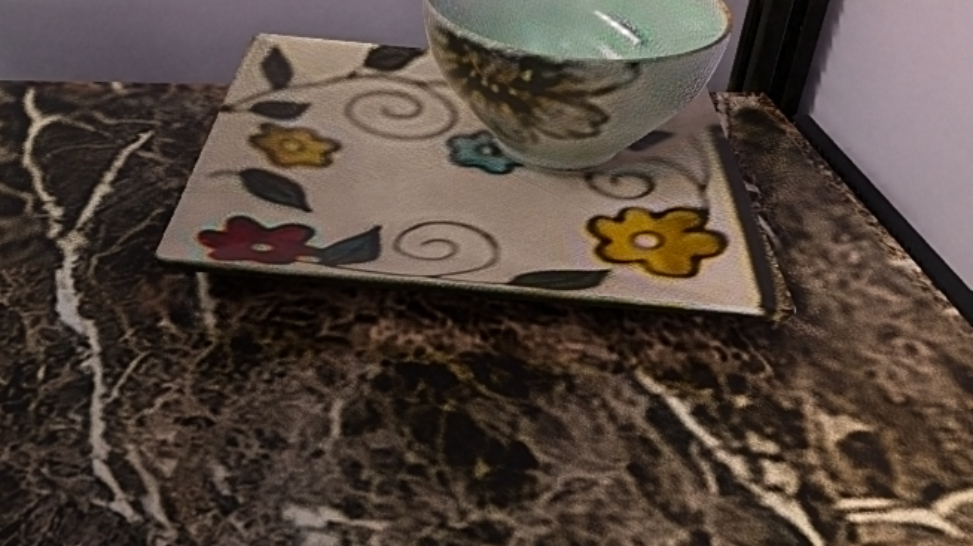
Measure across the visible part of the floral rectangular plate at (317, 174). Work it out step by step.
Physical span: about 21.0 cm
Edges: (202, 150), (751, 200)
Span in the image = sqrt((751 - 202)^2 + (200 - 150)^2) = 551 px
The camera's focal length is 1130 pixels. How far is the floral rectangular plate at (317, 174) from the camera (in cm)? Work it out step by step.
Depth = focal length * physical span / span in the image = 1130 * 21.0 / 551 = 43.1 cm
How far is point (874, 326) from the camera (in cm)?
39.7
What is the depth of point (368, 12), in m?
0.58
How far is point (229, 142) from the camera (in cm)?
44.0
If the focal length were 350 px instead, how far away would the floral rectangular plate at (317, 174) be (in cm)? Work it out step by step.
Depth = focal length * physical span / span in the image = 350 * 21.0 / 551 = 13.3 cm
